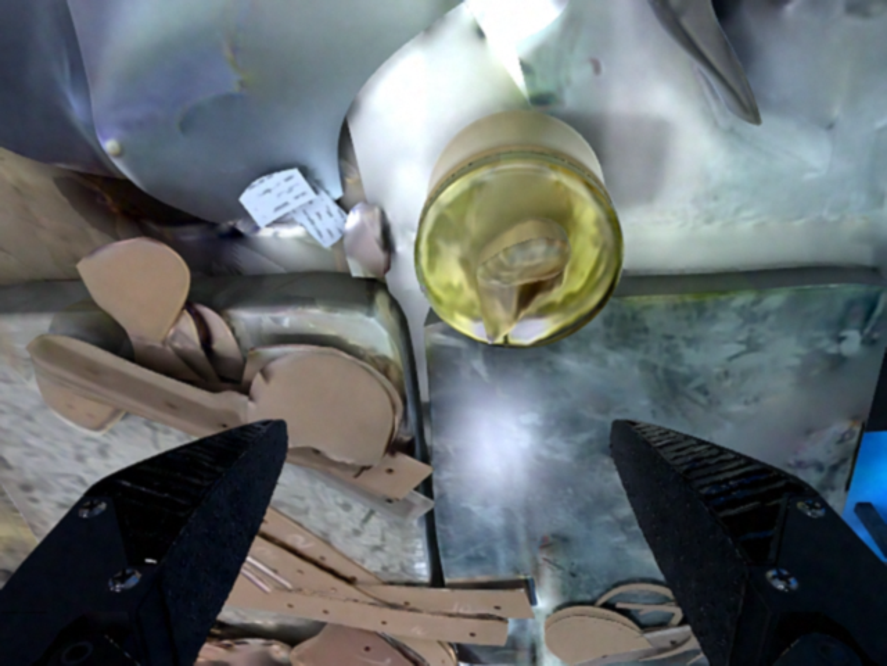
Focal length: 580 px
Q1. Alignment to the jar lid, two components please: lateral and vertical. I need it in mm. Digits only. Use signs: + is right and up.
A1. (34, 51)

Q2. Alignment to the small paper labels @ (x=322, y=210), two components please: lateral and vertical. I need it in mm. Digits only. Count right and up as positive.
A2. (-67, 38)

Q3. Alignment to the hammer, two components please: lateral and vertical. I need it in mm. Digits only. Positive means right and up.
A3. (91, 121)

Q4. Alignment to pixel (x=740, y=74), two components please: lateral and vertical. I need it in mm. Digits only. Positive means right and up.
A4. (118, 102)

